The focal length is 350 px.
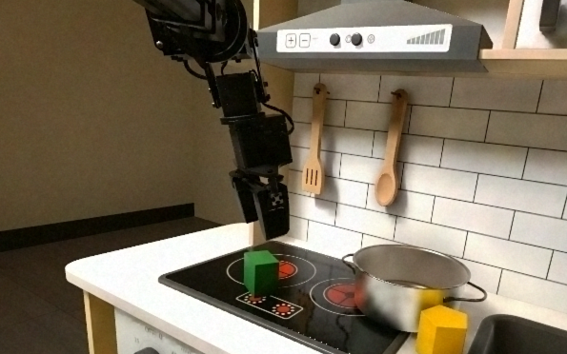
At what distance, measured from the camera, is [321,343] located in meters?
0.288

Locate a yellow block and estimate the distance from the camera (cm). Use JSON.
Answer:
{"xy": [443, 339], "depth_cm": 24.8}

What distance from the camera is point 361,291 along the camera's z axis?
32.4 centimetres

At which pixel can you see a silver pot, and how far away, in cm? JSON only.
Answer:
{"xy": [427, 280], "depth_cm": 37.8}

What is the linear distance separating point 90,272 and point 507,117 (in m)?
0.501

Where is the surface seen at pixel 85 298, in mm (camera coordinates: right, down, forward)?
(-226, 149, 475)

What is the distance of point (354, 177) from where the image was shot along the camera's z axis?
507 mm

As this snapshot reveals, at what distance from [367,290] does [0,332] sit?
143.3cm

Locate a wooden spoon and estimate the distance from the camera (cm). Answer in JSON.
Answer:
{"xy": [390, 177], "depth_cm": 45.0}

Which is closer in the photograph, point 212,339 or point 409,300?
point 409,300

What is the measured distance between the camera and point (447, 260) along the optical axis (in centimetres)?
35.8

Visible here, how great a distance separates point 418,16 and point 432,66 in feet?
0.156

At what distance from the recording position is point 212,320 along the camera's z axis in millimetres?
337

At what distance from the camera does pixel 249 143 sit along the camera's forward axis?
1.089 ft

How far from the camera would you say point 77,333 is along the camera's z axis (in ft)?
4.245

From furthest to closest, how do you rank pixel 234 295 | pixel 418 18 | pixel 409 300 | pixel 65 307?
pixel 65 307
pixel 234 295
pixel 418 18
pixel 409 300

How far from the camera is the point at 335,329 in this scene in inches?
12.10

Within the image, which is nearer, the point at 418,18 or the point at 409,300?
the point at 409,300

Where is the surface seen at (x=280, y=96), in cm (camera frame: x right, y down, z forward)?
(0.6, -11.4, 54.9)

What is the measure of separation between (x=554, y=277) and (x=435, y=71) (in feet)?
0.899

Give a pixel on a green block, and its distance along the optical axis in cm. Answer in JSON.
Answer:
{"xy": [268, 278], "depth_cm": 37.1}
